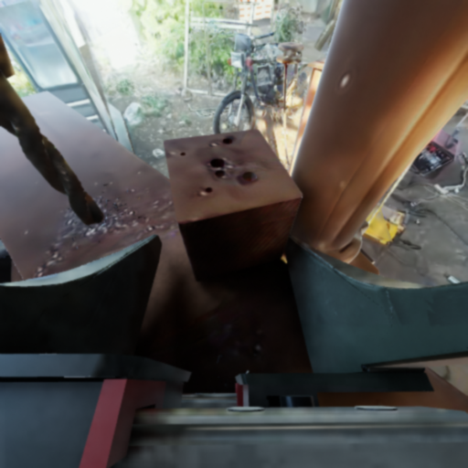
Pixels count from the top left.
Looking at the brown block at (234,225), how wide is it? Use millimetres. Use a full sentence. Measured across, the brown block at (234,225) comes to 65 mm.
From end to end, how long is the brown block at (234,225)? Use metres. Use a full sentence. The real-world length of the brown block at (234,225) comes to approximately 0.092 m.
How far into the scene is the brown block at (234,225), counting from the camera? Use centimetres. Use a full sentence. The z-distance from the camera to the brown block at (234,225) is 11.0 cm.
